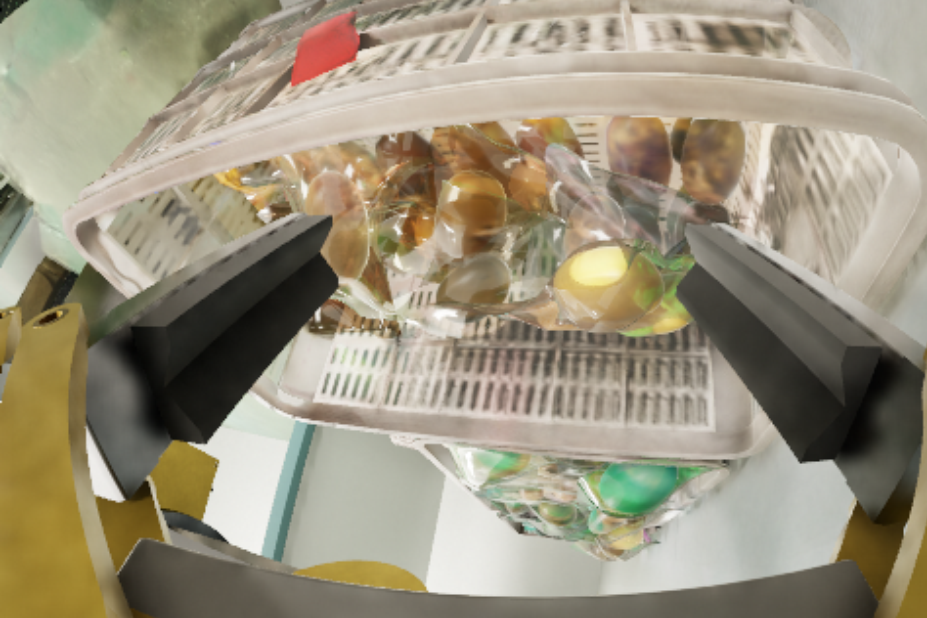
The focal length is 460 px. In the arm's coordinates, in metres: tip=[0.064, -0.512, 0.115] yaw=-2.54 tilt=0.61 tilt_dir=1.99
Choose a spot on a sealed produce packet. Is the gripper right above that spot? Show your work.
Sealed produce packet: pixel (597, 276)
Where the gripper would land: (532, 116)
Gap right in the image: about 0.053 m
Gap up in the image: about -0.181 m
Image right, in the arm's axes = (cos(yaw), sin(yaw)) = (cos(-2.54), sin(-2.54)) = (-0.824, -0.566)
Image up, in the arm's axes = (-sin(yaw), cos(yaw)) = (0.566, -0.824)
Move = gap right * image right + gap up * image up = 0.053 * (-0.824, -0.566) + (-0.181) * (0.566, -0.824) = (-0.146, 0.119) m
Goal = tip + move = (0.064, -0.512) + (-0.146, 0.119) = (-0.082, -0.393) m
Distance to move = sqrt((-0.146)^2 + 0.119^2) = 0.188 m
Lined up (within 0.02 m)? 0.188 >= 0.02, so no
